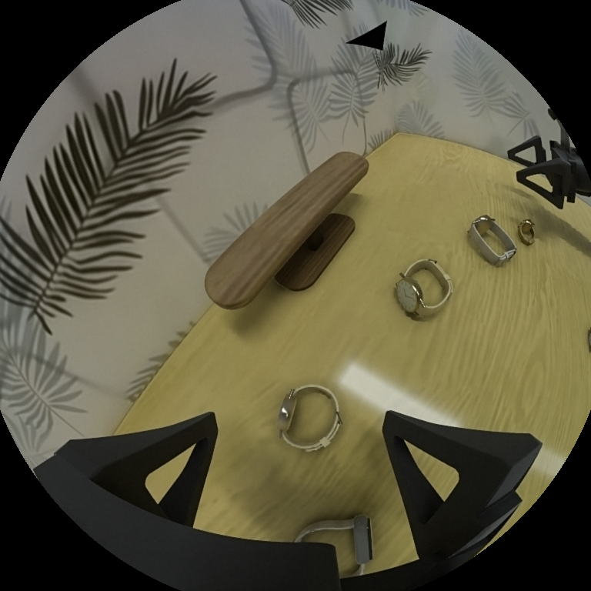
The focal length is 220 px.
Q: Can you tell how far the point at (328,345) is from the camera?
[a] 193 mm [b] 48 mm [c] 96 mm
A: [a] 193 mm
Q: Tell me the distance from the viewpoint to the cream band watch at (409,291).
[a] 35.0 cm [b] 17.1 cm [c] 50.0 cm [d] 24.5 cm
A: [b] 17.1 cm
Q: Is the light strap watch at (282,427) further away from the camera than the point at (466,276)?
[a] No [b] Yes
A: [a] No
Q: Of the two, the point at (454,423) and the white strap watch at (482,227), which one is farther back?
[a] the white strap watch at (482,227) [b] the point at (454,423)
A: [a] the white strap watch at (482,227)
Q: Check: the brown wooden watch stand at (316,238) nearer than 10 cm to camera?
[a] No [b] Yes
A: [a] No
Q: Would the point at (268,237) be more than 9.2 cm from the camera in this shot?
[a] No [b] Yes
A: [b] Yes
